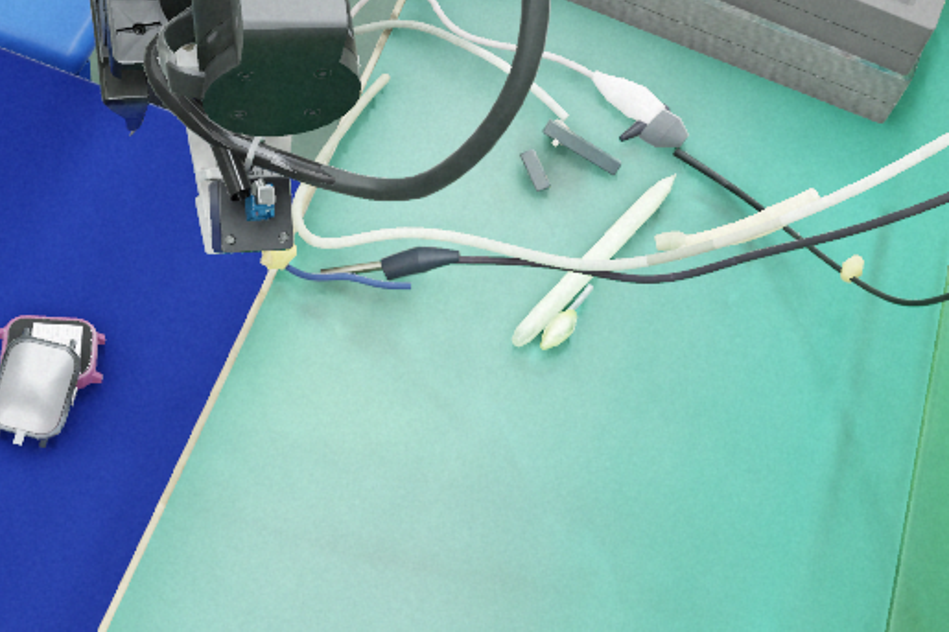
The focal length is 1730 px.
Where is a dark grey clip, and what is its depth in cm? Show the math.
Position in the image: (610, 163)
Edge pixels: (545, 125), (617, 172)
Size in pixels = √((617 - 545)² + (172 - 125)²) = 86 px
Real size ≈ 4.7 cm
Depth = focal length × real size / size in pixels = 1730 × 4.7 / 86 = 94.5 cm
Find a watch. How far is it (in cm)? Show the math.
Position in the image: (41, 380)
Edge pixels: (21, 444), (47, 339)
Size in pixels = √((47 - 21)² + (444 - 339)²) = 108 px
Real size ≈ 5.6 cm
Depth = focal length × real size / size in pixels = 1730 × 5.6 / 108 = 89.7 cm
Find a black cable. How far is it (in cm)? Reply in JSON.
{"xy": [701, 166], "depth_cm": 94.9}
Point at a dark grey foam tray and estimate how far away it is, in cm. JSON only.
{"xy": [714, 24], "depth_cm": 99.0}
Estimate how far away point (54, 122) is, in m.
1.042
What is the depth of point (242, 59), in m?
0.586
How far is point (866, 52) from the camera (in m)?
0.965
